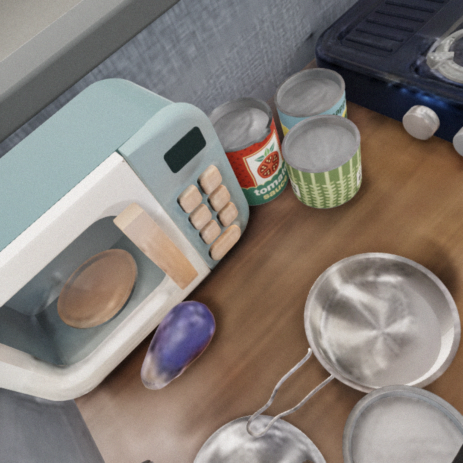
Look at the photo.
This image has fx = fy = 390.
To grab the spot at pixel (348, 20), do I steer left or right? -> right
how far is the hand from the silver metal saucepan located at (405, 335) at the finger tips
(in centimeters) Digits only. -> 17.6
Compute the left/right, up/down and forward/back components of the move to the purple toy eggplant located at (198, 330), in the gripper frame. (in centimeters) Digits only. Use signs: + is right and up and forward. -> (-2.3, -3.0, 13.6)
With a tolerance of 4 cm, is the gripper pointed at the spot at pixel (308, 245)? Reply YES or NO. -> NO
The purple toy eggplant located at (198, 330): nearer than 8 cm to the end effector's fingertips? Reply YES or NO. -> NO
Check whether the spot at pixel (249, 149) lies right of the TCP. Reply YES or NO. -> YES
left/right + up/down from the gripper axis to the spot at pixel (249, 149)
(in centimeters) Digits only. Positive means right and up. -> (1.7, 9.0)
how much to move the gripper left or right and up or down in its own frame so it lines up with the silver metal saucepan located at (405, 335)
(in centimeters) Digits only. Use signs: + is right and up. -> (12.3, -2.6)
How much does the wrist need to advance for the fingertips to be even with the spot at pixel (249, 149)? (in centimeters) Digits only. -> 20.9
